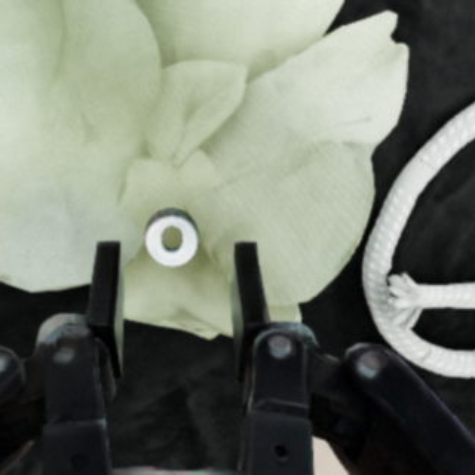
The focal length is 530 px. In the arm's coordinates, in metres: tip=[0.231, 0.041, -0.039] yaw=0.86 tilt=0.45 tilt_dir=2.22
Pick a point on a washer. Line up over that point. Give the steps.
Washer: at (190, 250)
Spot straight below the gripper: (163, 238)
Error right in the image: about 0.009 m
Error up in the image: about -0.001 m
Image right, in the arm's axes = (cos(yaw), sin(yaw)) = (cos(0.86), sin(0.86)) = (0.652, 0.758)
Image up, in the arm's axes = (-sin(yaw), cos(yaw)) = (-0.758, 0.652)
Move = error right * image right + error up * image up = 0.009 * (0.652, 0.758) + (-0.001) * (-0.758, 0.652) = (0.007, 0.006) m
Goal = tip + move = (0.231, 0.041) + (0.007, 0.006) = (0.238, 0.047) m
Distance to move = sqrt(0.007^2 + 0.006^2) = 0.009 m
Lined up before the move (within 0.02 m)? 0.009 < 0.02, so yes
